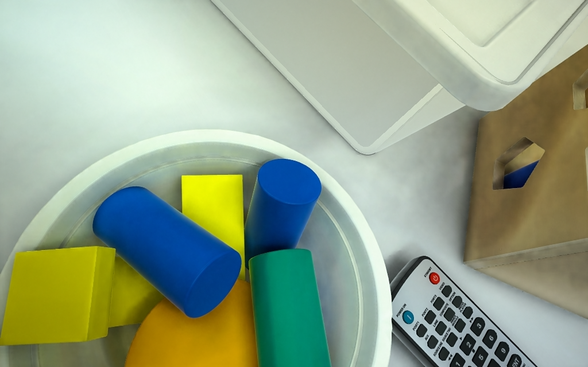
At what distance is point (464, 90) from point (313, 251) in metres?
0.110

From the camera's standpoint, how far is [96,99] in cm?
21.0

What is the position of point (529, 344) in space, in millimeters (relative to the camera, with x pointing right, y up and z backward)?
(164, -112, -227)

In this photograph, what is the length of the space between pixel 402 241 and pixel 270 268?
0.126 meters

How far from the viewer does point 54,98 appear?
0.203 m

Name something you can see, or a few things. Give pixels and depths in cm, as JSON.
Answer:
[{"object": "blue cylinder", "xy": [124, 219], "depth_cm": 13.3}, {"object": "white bin lid", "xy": [502, 45], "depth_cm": 13.9}, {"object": "green cylinder", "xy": [271, 277], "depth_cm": 13.8}]

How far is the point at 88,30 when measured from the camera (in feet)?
0.741

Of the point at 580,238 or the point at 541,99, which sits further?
the point at 541,99

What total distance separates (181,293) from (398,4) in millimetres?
140

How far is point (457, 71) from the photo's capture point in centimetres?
13.3

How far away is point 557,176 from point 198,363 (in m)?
0.216

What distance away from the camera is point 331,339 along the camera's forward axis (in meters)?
0.162

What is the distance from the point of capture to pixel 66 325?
0.102 m

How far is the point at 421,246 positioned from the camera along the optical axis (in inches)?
9.17

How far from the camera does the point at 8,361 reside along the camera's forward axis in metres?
0.108

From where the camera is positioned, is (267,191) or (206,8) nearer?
(267,191)

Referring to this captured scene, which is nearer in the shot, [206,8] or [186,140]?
[186,140]

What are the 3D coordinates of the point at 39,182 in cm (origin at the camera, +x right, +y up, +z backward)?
(-14.3, 0.0, -18.4)
